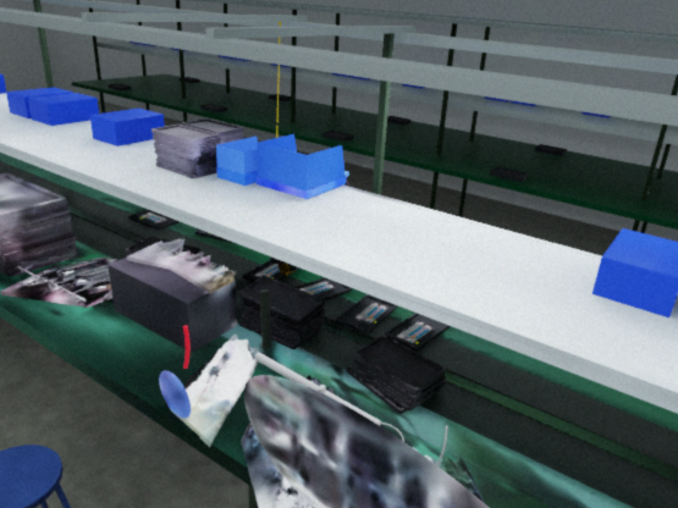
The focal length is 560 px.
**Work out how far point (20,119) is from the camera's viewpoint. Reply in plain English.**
The distance between the camera and point (20,119) comes out to 3.11 m.

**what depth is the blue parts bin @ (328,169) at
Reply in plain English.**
The distance between the camera and the blue parts bin @ (328,169) comes out to 2.21 m.

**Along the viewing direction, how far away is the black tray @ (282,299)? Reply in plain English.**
The camera sees the black tray @ (282,299) at a depth of 2.10 m.

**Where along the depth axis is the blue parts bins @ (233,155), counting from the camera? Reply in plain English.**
The estimated depth of the blue parts bins @ (233,155) from the camera is 2.25 m.

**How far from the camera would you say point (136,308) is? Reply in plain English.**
The depth of point (136,308) is 2.11 m.

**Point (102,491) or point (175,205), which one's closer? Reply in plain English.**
Comparing point (175,205) with point (102,491), the nearer to the camera is point (175,205).

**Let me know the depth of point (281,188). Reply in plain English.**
From where the picture was taken, point (281,188) is about 2.20 m away.

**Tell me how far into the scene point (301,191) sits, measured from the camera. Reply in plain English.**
Point (301,191) lies at roughly 2.15 m from the camera.

